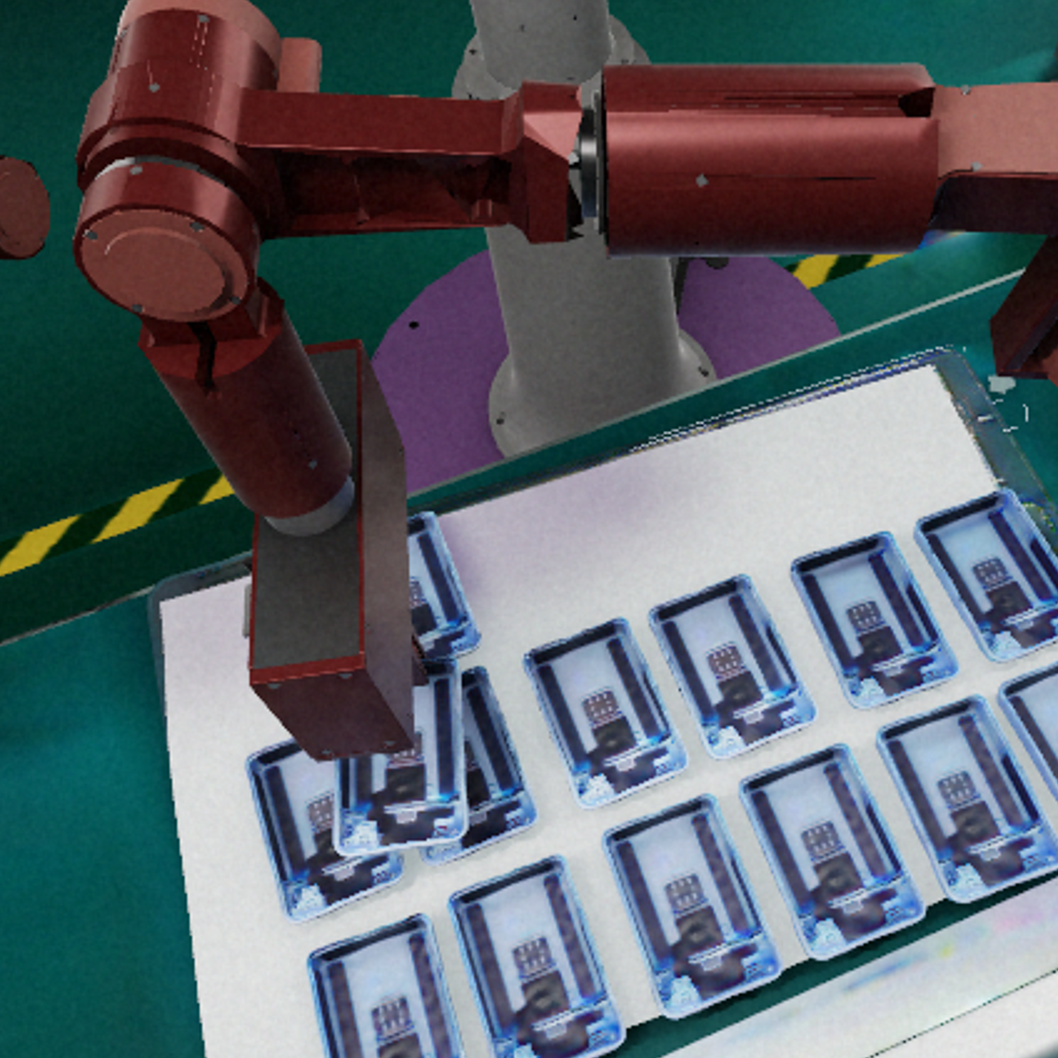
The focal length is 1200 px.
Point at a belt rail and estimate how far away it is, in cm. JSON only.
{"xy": [1014, 931], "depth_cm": 60.3}
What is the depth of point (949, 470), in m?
0.736
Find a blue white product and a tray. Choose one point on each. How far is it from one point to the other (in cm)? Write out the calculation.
Blue white product: pixel (839, 592), depth ≈ 69.7 cm
Tray: pixel (959, 385), depth ≈ 76.9 cm
Difference in the image plane ≈ 15.8 cm
Depth difference = 76.9 − 69.7 = 7.2 cm
Distance = √(difference in the image plane² + depth difference²) = √(15.8² + 7.2²) = 17.4 cm
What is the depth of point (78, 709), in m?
0.694
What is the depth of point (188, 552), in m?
1.618
